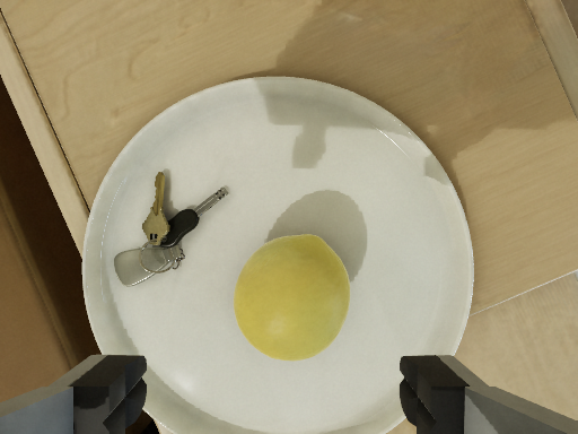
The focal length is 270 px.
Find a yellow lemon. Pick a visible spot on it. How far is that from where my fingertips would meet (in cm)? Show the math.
Where the fingertips would meet: pixel (274, 374), depth ≈ 8.3 cm
Yellow lemon: pixel (312, 288), depth ≈ 13.7 cm
Ahead = object depth - fingertip depth = 13.7 - 8.3 = 5.4 cm
Right of the fingertips ≈ 1.7 cm
Down from the fingertips ≈ -1.3 cm
Distance = sqrt(ahead^2 + right^2 + down^2) = sqrt(5.4^2 + 1.7^2 + (-1.3)^2) = 5.8 cm
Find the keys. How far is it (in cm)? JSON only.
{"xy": [138, 263], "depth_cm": 19.4}
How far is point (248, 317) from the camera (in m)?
0.142
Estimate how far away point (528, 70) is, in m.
0.196
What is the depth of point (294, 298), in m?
0.135
